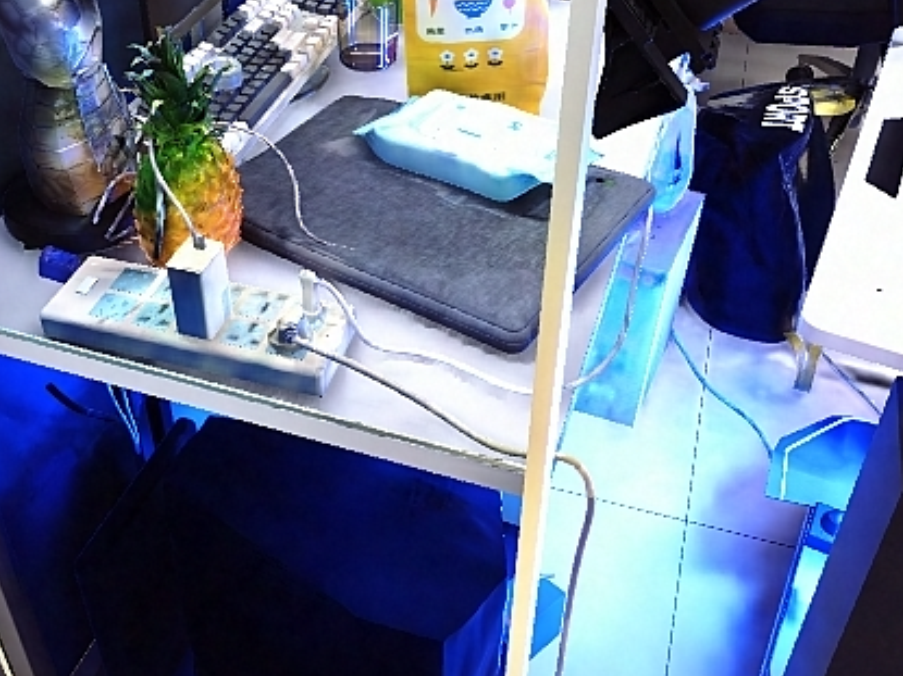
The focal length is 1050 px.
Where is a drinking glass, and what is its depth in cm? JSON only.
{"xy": [373, 40], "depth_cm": 128.4}
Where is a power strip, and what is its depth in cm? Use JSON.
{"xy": [140, 298], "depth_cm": 91.7}
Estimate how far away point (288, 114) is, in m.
1.23
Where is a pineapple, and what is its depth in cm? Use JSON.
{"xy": [207, 196], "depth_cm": 94.0}
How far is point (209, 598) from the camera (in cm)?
115.3
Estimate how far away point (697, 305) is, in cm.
201.4
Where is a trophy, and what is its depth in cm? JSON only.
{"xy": [59, 172], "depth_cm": 98.1}
